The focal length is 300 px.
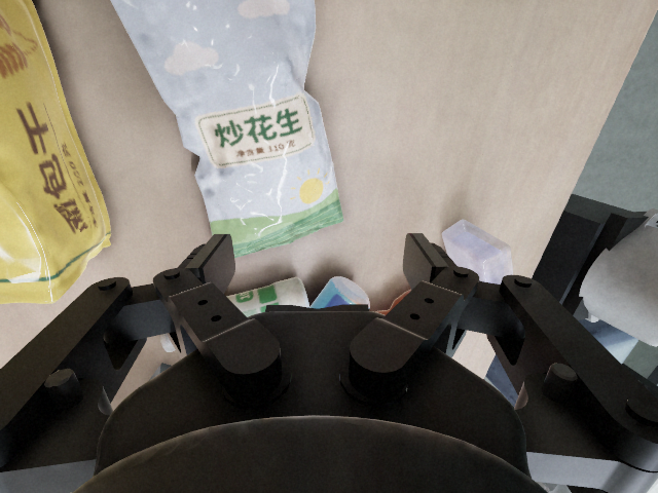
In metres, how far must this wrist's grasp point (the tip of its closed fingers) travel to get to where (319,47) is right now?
0.14

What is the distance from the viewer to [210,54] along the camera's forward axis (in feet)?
0.50

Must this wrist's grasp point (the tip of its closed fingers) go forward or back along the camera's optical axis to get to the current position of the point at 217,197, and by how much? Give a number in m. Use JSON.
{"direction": "forward", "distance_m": 0.051}

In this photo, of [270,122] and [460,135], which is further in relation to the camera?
[460,135]

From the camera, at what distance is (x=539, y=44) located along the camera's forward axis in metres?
0.26

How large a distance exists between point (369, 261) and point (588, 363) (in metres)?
0.23

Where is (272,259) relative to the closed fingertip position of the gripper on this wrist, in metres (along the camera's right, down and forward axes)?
(-0.044, 0.011, 0.107)

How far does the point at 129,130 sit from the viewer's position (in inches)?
7.43

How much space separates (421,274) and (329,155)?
0.13 metres

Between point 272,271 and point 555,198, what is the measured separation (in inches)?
13.06

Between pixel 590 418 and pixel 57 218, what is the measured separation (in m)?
0.22

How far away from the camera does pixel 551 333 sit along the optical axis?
7.8 centimetres

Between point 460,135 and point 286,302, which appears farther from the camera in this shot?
point 460,135

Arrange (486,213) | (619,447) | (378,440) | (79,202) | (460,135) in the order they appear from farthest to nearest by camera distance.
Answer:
(486,213) > (460,135) > (79,202) > (619,447) > (378,440)

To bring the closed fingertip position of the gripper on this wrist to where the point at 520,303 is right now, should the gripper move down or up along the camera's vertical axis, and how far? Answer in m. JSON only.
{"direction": "down", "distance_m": 0.017}

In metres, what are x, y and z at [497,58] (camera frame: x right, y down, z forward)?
(0.138, -0.155, 0.248)

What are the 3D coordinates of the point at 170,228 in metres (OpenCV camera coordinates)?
(-0.117, -0.013, 0.223)

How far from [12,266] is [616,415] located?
0.23m

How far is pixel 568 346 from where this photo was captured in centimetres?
7.4

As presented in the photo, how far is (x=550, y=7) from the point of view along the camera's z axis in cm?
24.3

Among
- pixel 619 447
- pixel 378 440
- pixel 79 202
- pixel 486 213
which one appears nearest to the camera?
pixel 378 440

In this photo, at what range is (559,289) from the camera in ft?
1.51

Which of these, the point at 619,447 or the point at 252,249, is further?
the point at 252,249

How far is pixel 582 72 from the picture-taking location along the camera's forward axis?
282 millimetres

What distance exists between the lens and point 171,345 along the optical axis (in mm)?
231

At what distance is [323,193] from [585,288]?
1.419 ft

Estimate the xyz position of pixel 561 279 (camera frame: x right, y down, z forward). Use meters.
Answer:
(0.352, 0.050, 0.455)
